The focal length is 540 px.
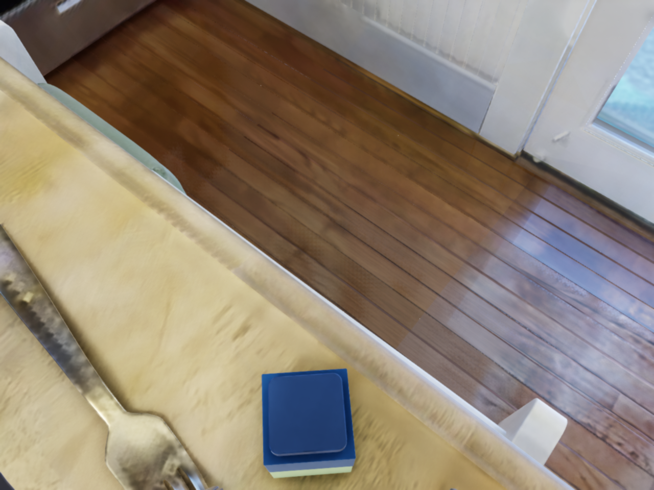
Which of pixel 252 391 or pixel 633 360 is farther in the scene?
pixel 633 360

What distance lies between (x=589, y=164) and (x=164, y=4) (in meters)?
1.384

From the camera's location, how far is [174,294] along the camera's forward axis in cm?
26.1

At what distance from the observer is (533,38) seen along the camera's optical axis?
1177 mm

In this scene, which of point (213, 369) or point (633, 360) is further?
point (633, 360)

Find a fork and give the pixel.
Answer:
[130, 445]

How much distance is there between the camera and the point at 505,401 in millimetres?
1133

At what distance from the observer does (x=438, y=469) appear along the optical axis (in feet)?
0.727

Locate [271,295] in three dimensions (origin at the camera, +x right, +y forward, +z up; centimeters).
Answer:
(-2.7, 26.1, -2.5)

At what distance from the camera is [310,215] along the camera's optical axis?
4.463ft

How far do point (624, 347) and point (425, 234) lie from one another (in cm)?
50.5

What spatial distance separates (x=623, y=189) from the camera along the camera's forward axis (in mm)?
1322

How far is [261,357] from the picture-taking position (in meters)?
0.245

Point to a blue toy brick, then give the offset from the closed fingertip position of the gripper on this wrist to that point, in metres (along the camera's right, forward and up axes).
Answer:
[310, 440], offset (-0.007, 0.037, 0.003)

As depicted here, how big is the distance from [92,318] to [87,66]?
159.8cm

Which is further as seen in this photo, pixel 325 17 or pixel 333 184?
pixel 325 17

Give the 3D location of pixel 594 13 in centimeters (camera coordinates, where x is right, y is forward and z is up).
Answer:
(53.2, 107.4, 46.0)

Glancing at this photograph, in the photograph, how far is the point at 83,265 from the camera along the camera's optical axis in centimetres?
26.8

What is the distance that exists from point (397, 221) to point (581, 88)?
0.510 meters
